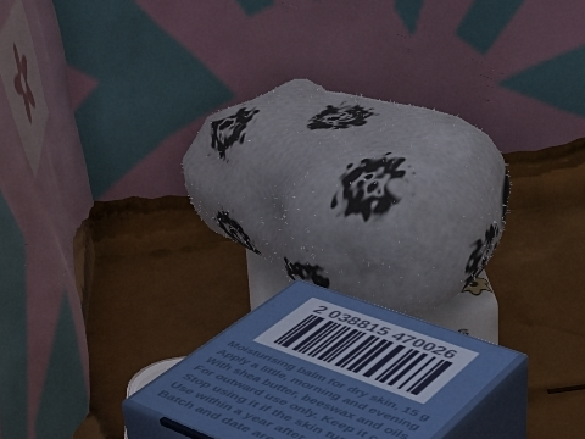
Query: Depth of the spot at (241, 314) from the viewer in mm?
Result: 268 millimetres
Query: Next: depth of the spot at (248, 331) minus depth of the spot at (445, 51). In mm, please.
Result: -120 millimetres
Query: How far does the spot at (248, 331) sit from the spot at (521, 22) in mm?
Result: 145 millimetres
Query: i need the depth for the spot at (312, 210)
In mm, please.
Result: 217 millimetres
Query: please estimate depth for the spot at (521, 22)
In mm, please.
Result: 284 millimetres
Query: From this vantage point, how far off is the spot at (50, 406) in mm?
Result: 198 millimetres
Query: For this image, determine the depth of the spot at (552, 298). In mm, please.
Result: 264 millimetres
